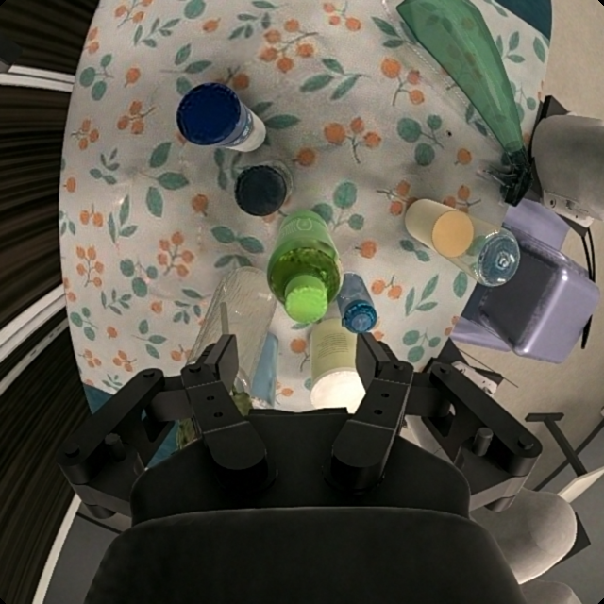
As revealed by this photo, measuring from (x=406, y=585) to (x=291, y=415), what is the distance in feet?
0.224

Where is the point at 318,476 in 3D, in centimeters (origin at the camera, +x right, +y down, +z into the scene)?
(0.4, 4.0, 5.9)

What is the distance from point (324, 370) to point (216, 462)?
29.8cm

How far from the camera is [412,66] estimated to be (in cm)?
27.1

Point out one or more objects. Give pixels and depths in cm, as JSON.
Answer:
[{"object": "translucent green container", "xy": [463, 34], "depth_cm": 18.4}, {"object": "blue-capped white bottle", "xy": [258, 130], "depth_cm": 26.4}, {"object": "green bottle", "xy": [300, 256], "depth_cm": 21.1}, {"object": "clear beige container", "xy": [466, 242], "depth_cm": 22.4}]

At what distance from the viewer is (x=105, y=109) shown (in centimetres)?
28.6

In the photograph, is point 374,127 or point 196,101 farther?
point 374,127

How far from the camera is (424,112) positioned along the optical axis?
0.301 meters

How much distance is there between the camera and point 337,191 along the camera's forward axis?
0.354m

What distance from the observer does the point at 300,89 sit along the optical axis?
29.3cm

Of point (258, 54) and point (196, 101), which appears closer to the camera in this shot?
point (196, 101)

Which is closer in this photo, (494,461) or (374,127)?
(494,461)

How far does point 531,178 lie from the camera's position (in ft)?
0.998

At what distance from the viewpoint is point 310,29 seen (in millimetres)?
252

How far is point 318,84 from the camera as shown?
28.9 centimetres

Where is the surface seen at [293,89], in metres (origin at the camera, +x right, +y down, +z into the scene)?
(-0.010, -0.262, 0.293)

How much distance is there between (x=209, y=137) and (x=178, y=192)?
0.659 ft

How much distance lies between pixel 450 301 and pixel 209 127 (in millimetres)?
413
